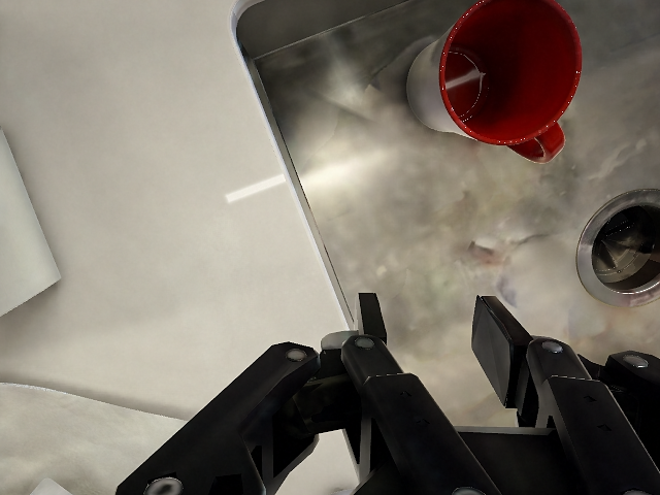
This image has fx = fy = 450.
1. i need the depth for the red white mug @ <516, 99>
About 0.330m
2. Q: distance between the spot at pixel <273, 153> and the red white mug @ <516, 99>?
About 0.209m
3. Of the spot at pixel <579, 457> and the spot at pixel <323, 23>, is the latter farther from the camera? True or false?
True
4. camera to the spot at pixel <116, 78> distance pls
About 0.204m
5. Give me the depth of the spot at pixel <149, 345>.
About 0.235m
6. i need the depth for the spot at pixel <55, 392>
About 0.232m
7. How far does the spot at pixel <273, 153> lie from the point of view of this shot?
About 0.216m
8. Kindly provide the distance between the spot at pixel <116, 78> and the spot at pixel <55, 392>.
About 0.161m
